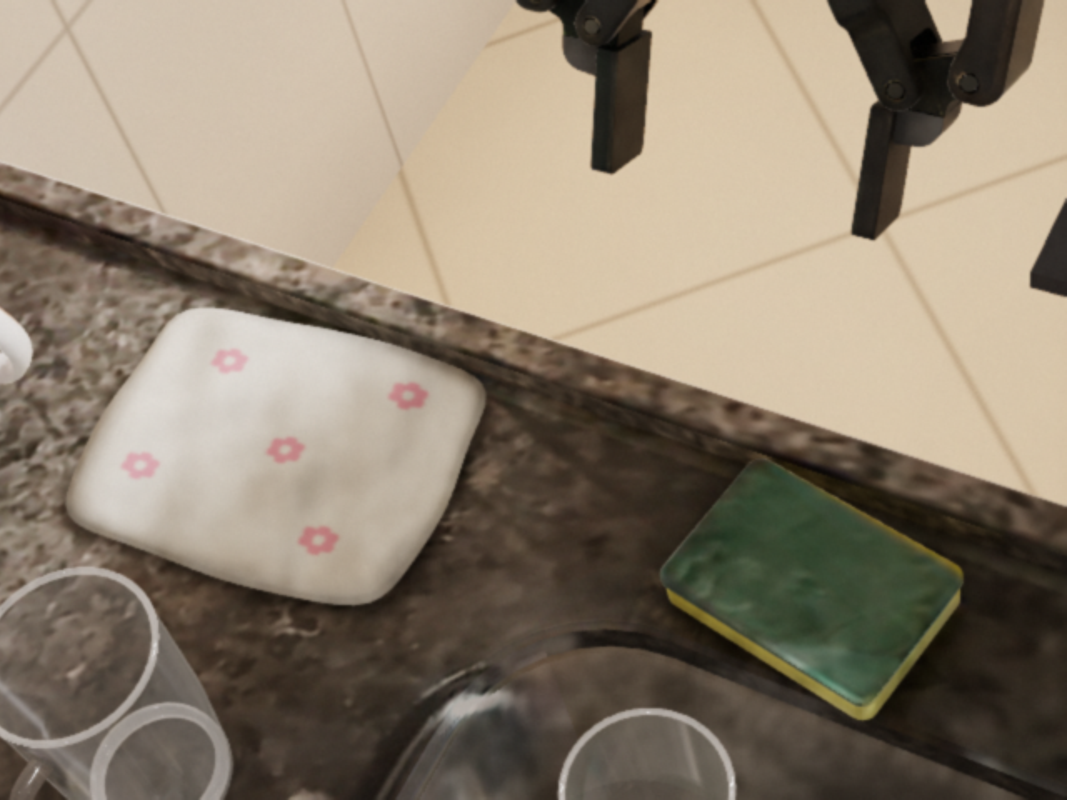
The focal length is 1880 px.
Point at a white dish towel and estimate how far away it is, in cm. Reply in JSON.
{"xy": [314, 515], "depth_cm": 92.1}
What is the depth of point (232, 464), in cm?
94.9
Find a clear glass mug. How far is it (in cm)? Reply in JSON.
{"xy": [49, 650], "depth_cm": 82.4}
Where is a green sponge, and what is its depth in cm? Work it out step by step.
Position in the image: (877, 604)
Edge pixels: (705, 515), (921, 651)
Size in pixels = sqrt((921 - 705)^2 + (651 - 515)^2) = 255 px
Real size: about 11.3 cm
Distance from the camera = focal length * real size / size in pixels = 1880 * 11.3 / 255 = 83.3 cm
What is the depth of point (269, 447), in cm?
95.0
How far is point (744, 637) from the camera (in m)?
0.822
